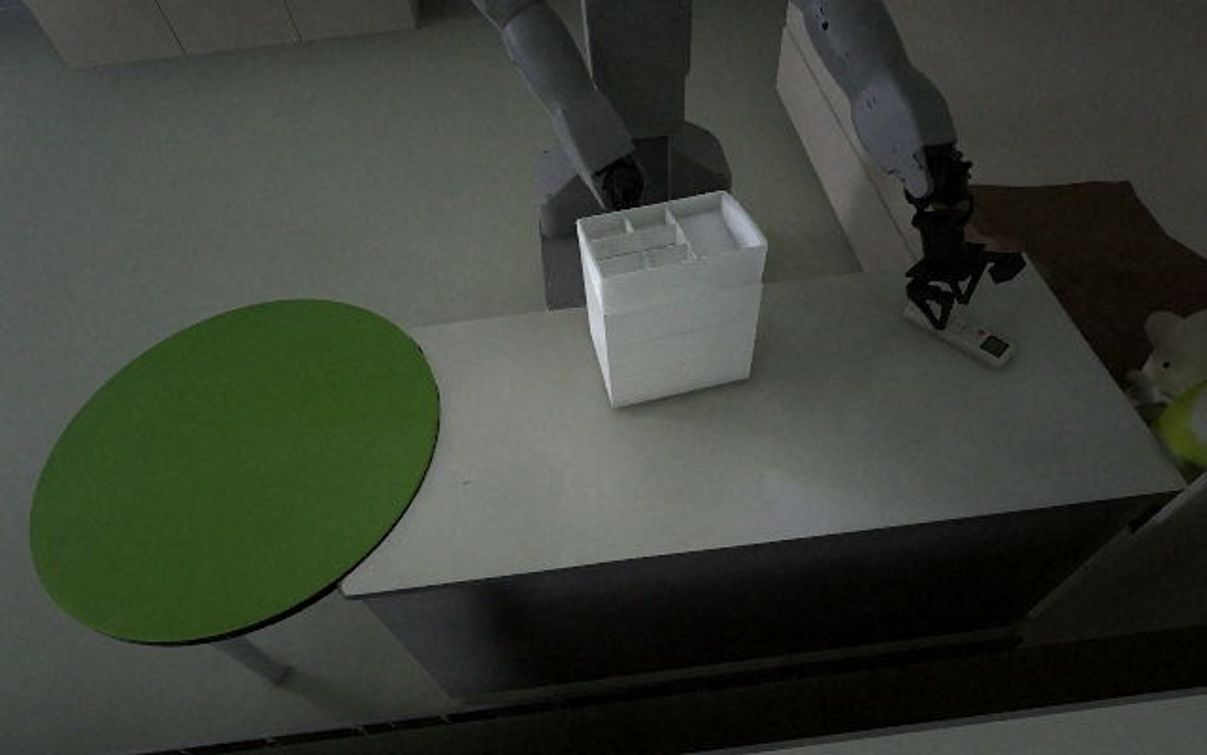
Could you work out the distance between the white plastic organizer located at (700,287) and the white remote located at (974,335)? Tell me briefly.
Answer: That's roughly 482 millimeters.
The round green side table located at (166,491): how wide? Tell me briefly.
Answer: About 591 millimeters across.
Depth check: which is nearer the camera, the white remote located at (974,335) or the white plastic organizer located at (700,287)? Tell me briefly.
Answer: The closer one is the white plastic organizer.
